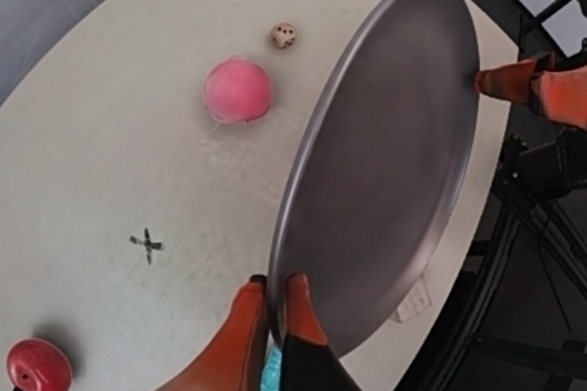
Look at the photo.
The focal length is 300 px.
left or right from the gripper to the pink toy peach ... left
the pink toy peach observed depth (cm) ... 29
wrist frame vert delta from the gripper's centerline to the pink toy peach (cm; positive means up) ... 4
